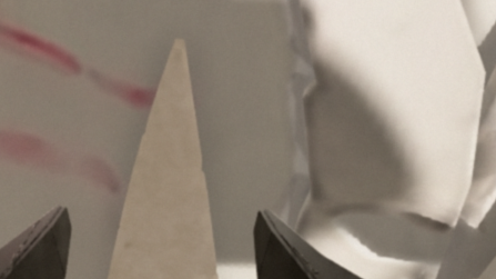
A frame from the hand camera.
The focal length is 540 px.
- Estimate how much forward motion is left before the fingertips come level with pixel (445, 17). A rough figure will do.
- 3 cm
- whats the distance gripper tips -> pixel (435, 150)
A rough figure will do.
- 8 cm
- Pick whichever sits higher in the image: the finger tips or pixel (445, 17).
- pixel (445, 17)
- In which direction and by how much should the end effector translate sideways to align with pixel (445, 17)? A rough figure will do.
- 7 cm right
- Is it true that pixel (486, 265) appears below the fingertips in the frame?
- yes
